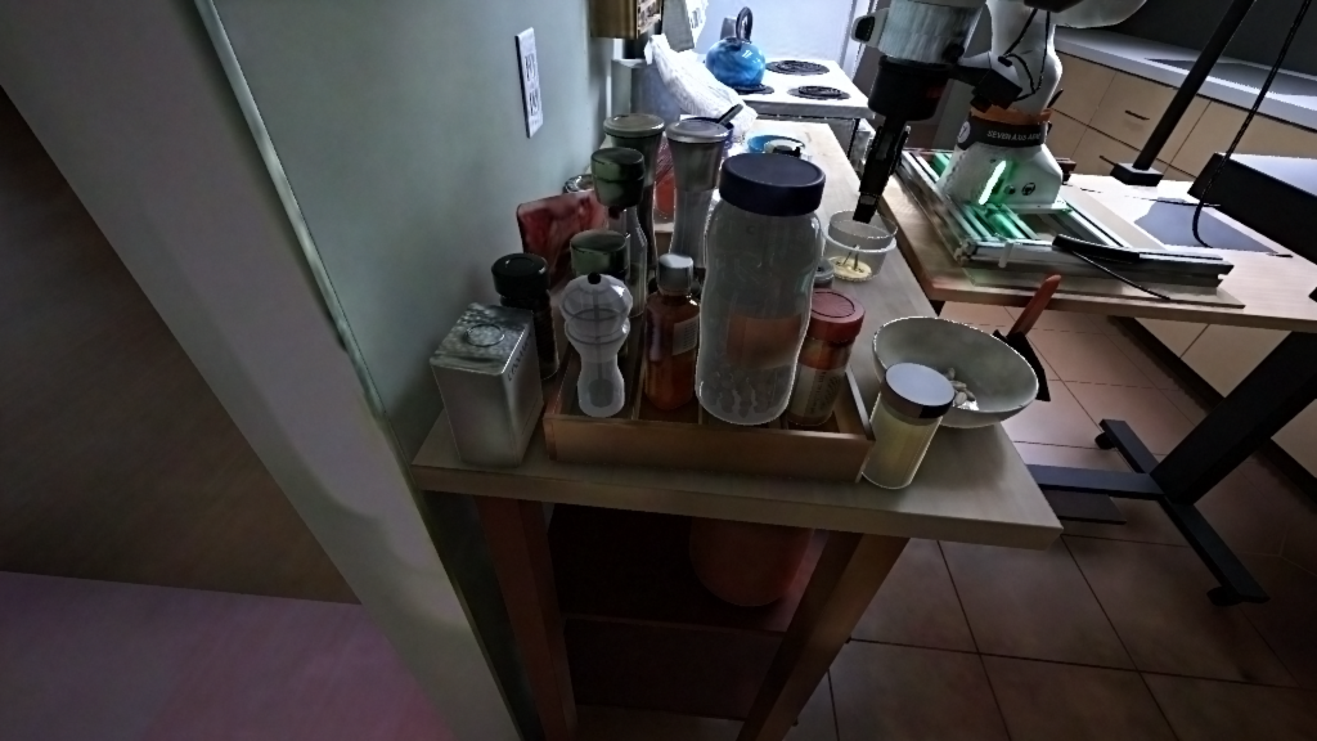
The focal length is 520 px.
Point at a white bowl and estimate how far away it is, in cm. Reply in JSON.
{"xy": [939, 346], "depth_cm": 54.6}
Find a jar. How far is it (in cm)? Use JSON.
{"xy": [762, 242], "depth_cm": 31.5}
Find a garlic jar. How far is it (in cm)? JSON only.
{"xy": [920, 408], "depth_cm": 37.2}
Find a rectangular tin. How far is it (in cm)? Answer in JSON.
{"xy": [475, 378], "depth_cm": 36.9}
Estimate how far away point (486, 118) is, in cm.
53.6
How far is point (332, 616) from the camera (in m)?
1.211
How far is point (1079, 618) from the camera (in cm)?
127.2
